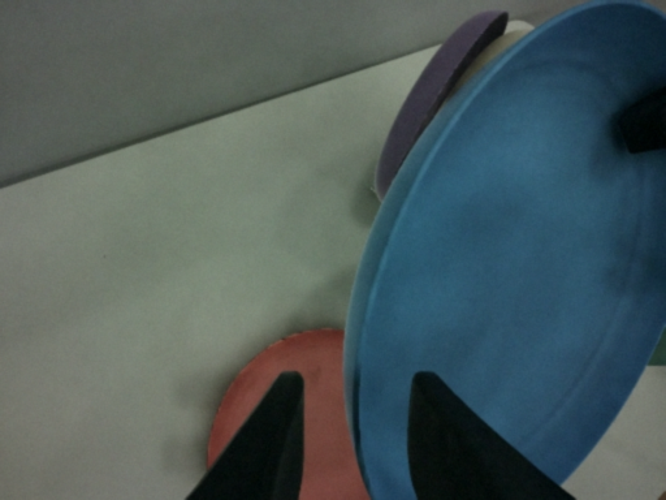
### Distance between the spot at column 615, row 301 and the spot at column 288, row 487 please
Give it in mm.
209

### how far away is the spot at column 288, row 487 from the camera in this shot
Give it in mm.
65

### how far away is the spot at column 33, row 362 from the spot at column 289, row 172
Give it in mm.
309

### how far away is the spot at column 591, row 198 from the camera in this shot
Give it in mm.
167

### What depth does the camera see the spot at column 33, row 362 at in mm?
318

